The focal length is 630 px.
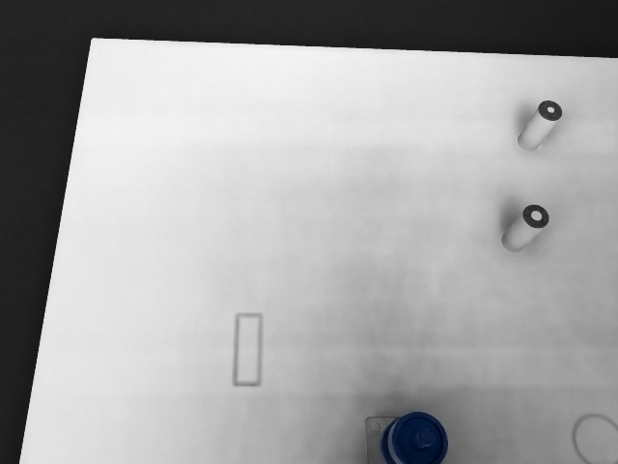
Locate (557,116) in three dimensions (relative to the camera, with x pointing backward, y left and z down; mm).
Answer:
(-201, -79, -37)

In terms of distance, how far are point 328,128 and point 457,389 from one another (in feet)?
0.31

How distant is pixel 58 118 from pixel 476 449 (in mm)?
172

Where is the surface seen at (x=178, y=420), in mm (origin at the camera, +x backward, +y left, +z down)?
(-173, 36, 52)

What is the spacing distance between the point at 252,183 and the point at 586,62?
0.442 ft

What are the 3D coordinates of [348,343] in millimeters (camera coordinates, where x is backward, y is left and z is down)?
(-185, -11, 33)

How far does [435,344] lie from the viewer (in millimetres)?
187

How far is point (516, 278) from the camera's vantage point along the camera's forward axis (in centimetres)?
19.7

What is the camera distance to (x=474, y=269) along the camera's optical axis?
7.78 inches

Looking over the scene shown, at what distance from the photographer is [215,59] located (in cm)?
22.5

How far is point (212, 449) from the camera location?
0.559ft

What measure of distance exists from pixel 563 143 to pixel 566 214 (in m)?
0.03

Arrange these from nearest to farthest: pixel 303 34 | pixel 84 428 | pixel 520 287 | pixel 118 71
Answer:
pixel 84 428
pixel 520 287
pixel 118 71
pixel 303 34

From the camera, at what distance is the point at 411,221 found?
203 millimetres

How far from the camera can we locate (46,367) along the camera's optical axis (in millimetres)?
176

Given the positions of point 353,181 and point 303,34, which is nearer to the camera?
point 353,181

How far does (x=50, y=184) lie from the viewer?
20.7 centimetres

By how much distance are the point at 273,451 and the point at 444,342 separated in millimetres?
59

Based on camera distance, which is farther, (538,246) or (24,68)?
(24,68)

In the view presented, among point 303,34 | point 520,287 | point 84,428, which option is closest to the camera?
point 84,428

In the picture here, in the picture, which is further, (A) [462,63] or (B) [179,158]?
(A) [462,63]

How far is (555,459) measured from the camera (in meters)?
0.17

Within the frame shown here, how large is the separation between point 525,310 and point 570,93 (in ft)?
0.29
